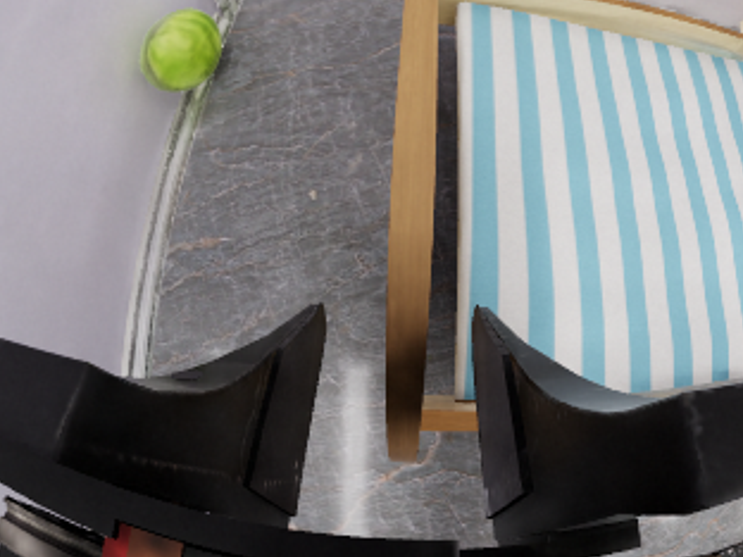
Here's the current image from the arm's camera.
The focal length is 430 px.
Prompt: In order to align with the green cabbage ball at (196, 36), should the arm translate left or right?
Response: left

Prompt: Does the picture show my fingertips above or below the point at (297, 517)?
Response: above

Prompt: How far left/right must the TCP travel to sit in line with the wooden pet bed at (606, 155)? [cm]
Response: right 15.9 cm

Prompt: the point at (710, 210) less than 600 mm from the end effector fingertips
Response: yes

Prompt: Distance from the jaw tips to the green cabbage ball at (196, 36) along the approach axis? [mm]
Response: 340 mm

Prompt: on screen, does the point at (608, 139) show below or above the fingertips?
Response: above

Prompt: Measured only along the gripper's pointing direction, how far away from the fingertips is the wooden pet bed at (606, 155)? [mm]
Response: 182 mm

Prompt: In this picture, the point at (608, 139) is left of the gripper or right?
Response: right

